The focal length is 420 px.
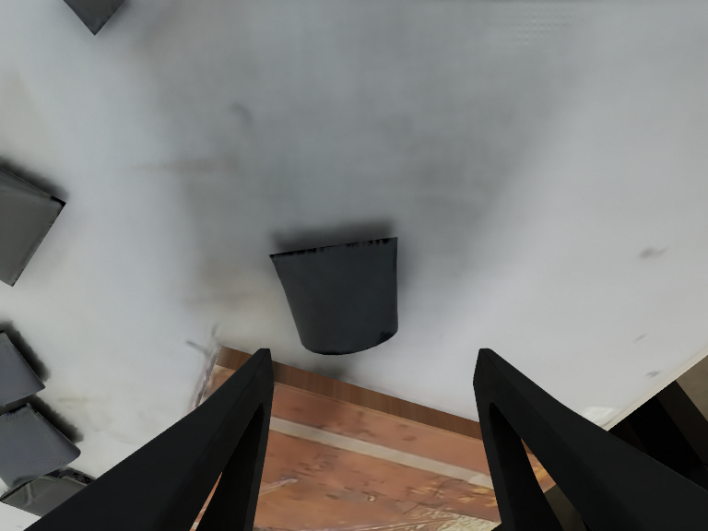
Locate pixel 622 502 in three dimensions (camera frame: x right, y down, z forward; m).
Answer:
(0.038, 0.034, 0.060)

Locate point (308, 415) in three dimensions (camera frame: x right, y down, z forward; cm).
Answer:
(-1.9, 6.4, 18.1)

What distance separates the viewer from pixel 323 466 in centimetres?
20.4

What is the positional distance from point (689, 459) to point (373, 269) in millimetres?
556

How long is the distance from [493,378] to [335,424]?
97 mm

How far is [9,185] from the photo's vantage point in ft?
0.395

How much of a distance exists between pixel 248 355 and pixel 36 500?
17.0 cm

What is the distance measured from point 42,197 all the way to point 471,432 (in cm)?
18.7

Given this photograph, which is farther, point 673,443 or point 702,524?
point 673,443

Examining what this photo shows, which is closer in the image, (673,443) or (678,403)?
(673,443)

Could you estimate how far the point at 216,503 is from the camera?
9.9 cm

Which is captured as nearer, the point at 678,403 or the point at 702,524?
the point at 702,524

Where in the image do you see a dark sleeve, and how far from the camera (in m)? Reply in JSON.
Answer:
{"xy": [315, 281], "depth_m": 0.137}

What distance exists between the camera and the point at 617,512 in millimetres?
61

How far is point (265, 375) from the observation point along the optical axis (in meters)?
0.114

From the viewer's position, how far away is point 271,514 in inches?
9.14

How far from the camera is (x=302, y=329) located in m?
0.142

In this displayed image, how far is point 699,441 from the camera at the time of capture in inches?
19.76
